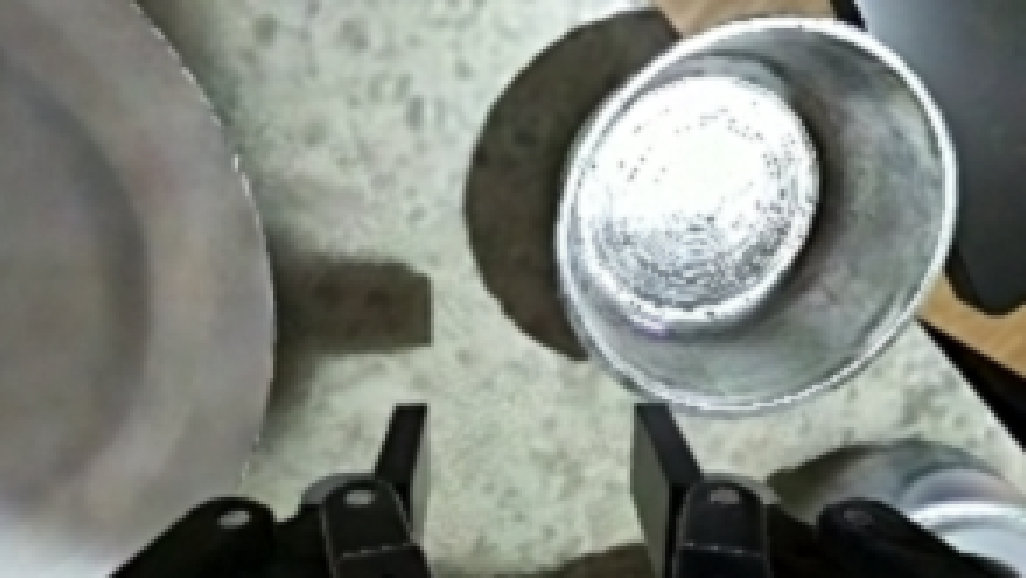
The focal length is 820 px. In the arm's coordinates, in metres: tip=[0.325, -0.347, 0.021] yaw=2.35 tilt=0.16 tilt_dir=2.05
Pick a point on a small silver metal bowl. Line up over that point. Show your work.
Small silver metal bowl: at (712, 250)
Spot straight below the gripper: (477, 307)
Gap right in the picture ≈ 0.075 m
Gap up in the picture ≈ 0.016 m
Picture right, in the arm's axes = (cos(yaw), sin(yaw)) = (cos(2.35), sin(2.35)) = (-0.703, 0.711)
Picture up, in the arm's axes = (-sin(yaw), cos(yaw)) = (-0.711, -0.703)
Move = gap right · picture right + gap up · picture up = 0.075 · (-0.703, 0.711) + 0.016 · (-0.711, -0.703) = (-0.064, 0.042) m
Target = tip + move = (0.325, -0.347) + (-0.064, 0.042) = (0.261, -0.305) m
Distance to move = √((-0.064)² + 0.042²) = 0.077 m
Already lined up (within 0.02 m)? 0.077 ≥ 0.02, so no
